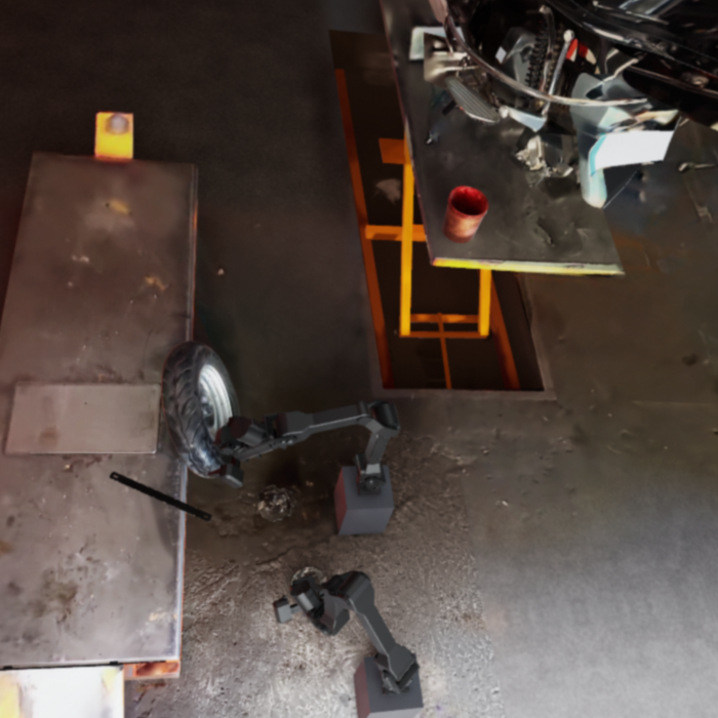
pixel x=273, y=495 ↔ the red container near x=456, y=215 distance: 0.99m
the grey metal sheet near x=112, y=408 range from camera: 2.42m
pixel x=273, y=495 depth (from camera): 2.51m
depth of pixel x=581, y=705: 2.31m
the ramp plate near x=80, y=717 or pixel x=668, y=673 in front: The ramp plate near x=80, y=717
